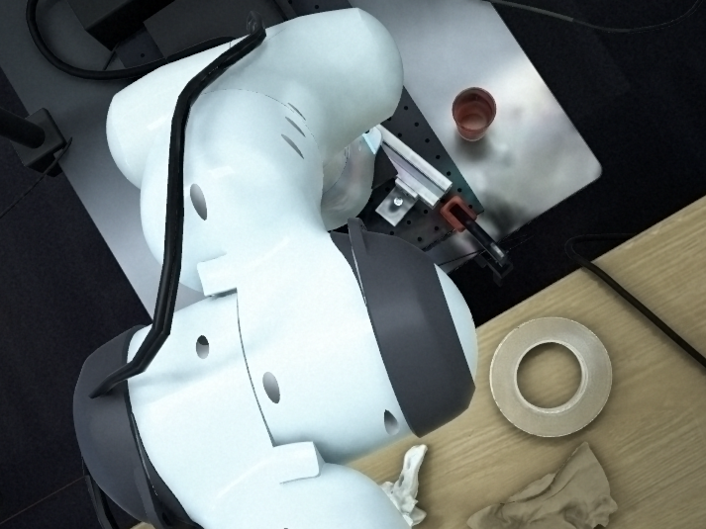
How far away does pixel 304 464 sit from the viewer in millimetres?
401

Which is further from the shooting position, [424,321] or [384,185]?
[384,185]

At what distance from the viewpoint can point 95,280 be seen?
1.894 meters

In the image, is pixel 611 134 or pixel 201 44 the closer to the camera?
pixel 201 44

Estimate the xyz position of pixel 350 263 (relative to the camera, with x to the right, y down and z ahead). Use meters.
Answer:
(-0.001, 0.000, 0.424)

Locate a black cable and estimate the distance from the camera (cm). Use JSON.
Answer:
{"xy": [612, 235], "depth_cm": 105.0}

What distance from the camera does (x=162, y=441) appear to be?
411 mm

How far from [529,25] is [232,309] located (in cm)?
155.8

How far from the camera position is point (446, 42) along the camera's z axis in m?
1.097

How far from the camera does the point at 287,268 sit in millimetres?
434

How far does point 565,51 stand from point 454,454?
113.2 cm

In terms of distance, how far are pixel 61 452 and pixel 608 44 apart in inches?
58.64

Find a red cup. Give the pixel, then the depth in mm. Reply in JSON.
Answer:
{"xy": [473, 127], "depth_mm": 1083}

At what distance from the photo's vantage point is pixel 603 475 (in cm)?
91.7

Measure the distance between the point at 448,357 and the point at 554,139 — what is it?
2.396ft

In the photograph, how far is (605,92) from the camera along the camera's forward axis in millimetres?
1789

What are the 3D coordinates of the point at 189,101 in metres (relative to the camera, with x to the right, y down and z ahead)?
(-0.090, -0.090, 0.465)

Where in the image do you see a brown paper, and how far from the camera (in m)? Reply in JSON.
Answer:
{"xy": [537, 512], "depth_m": 0.935}

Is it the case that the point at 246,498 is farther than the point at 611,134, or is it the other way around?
the point at 611,134

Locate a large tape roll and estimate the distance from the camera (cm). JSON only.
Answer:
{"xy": [592, 382], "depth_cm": 92.1}

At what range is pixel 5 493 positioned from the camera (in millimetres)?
1881
